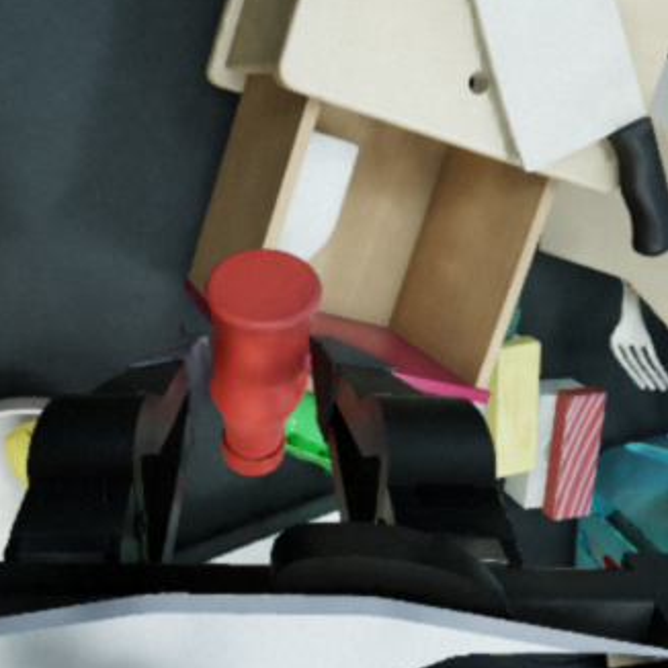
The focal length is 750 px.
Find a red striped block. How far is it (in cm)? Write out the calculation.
Position in the image: (570, 468)
Edges: (566, 518), (582, 387)
Apparent size = sqrt((582 - 566)**2 + (518 - 387)**2) = 132 px
Physical size ~ 7.7 cm
Distance = focal length * physical size / apparent size = 750 * 7.7 / 132 = 43.8 cm
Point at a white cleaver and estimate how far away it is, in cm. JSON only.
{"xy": [548, 3], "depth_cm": 26.3}
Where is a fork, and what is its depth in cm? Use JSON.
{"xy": [628, 337], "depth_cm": 36.4}
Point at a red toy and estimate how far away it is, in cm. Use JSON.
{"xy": [273, 316], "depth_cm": 19.1}
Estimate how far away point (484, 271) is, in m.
0.327
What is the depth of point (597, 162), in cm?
29.1
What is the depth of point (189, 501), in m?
0.397
